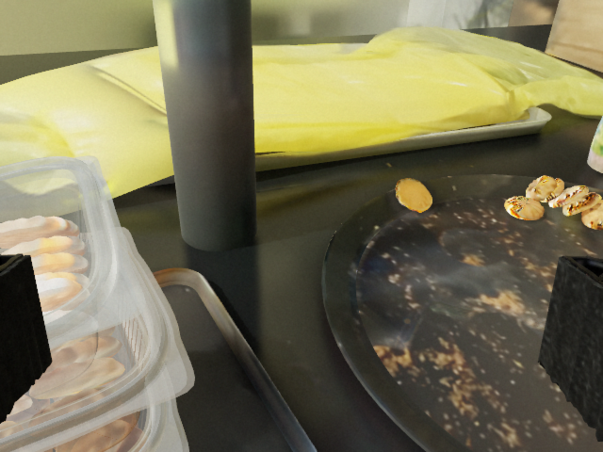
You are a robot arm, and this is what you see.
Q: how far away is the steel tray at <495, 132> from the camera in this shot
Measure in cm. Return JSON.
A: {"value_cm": 68.1}
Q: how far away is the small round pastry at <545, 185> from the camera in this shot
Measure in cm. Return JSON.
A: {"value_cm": 52.4}
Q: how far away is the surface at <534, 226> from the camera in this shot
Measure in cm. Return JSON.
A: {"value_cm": 50.2}
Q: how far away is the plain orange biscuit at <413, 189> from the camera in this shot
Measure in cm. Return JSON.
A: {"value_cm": 52.7}
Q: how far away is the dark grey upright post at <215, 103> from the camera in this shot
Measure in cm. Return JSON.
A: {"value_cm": 38.1}
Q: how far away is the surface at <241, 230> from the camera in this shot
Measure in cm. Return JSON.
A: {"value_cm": 45.4}
